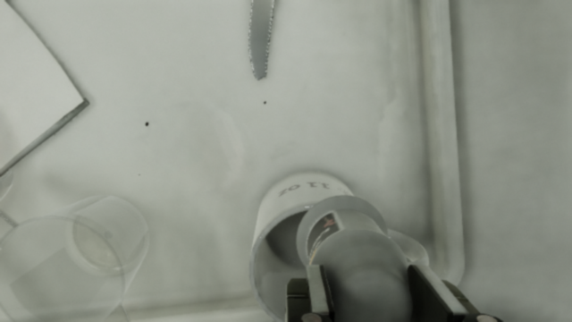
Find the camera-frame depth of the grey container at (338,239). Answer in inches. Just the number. 6.6
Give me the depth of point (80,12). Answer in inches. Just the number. 12.7
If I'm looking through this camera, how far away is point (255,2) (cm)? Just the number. 31.9
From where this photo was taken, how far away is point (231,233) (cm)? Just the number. 35.4
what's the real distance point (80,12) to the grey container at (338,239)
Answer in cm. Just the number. 26.8
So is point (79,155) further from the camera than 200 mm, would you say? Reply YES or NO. YES
